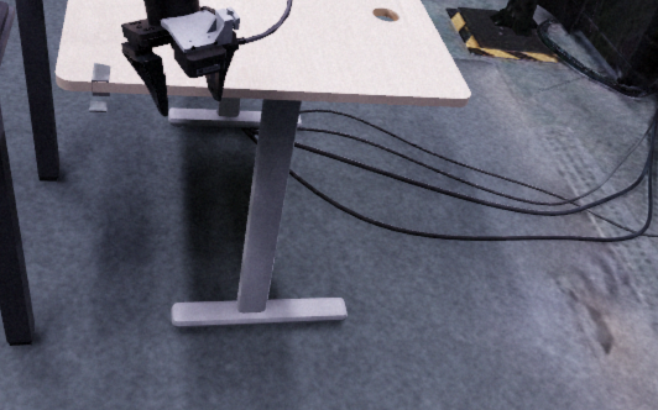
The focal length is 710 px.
Quick one: depth of the spot at pixel (586, 369)? Answer in cm.
=> It's about 152 centimetres away.
For this image, determine the depth of the spot at pixel (149, 189). Answer in cm.
=> The camera is 170 centimetres from the spot at pixel (149, 189).
Estimate how far from the lens the spot at pixel (303, 377) is. Answer in cm.
=> Close to 139 centimetres.
Is the spot at pixel (102, 179) more in the foreground than the spot at pixel (35, 268)?
=> nope
